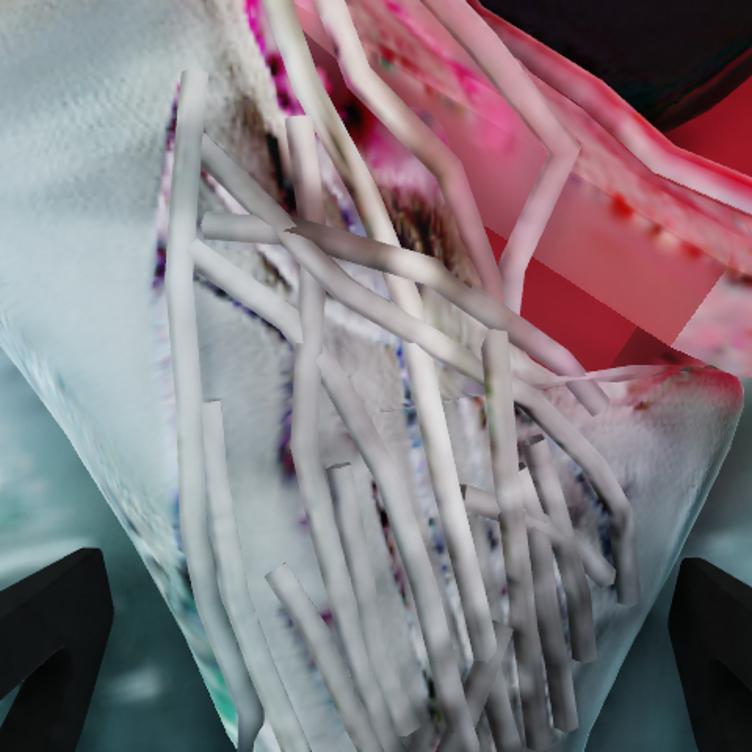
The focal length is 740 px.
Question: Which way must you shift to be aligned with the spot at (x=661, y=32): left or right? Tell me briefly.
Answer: From what I can see, right.

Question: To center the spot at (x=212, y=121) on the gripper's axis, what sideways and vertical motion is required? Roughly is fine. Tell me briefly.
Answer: The offset is 2 centimetres to the left and 7 centimetres up.

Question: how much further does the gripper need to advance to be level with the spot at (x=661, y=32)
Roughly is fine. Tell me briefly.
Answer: 5 centimetres forward.

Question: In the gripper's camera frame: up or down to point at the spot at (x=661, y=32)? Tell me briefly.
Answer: Up, in the image.

